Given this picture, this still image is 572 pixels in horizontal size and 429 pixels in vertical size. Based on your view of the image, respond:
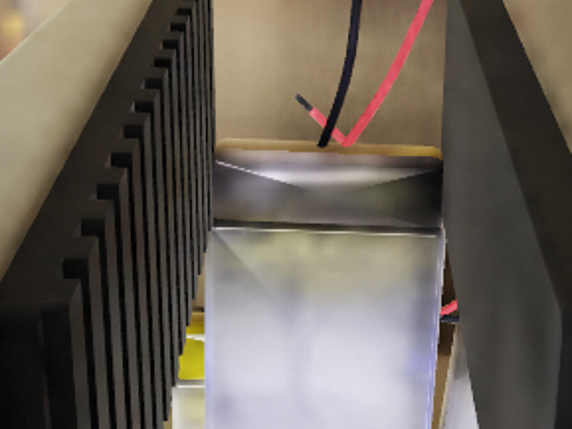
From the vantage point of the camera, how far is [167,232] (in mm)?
83

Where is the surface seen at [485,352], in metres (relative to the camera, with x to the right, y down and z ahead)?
(0.011, 0.008, 0.078)

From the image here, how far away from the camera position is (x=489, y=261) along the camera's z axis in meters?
0.08

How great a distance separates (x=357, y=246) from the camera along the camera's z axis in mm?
113

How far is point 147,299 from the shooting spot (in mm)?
75

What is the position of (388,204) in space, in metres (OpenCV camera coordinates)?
(0.008, -0.001, 0.112)

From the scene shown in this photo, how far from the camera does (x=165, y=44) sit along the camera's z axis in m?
0.09

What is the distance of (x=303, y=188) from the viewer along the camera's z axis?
0.367ft

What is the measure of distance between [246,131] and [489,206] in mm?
60

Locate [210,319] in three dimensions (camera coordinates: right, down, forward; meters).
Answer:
(-0.006, 0.009, 0.116)

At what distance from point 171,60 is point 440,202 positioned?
0.04 meters

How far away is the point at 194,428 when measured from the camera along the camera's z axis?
0.462ft

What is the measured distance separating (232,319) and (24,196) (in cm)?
5.6

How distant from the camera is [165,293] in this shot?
81mm

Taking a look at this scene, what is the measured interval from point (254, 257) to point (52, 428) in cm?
6.0

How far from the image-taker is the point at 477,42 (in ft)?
0.28

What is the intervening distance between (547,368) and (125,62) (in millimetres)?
37
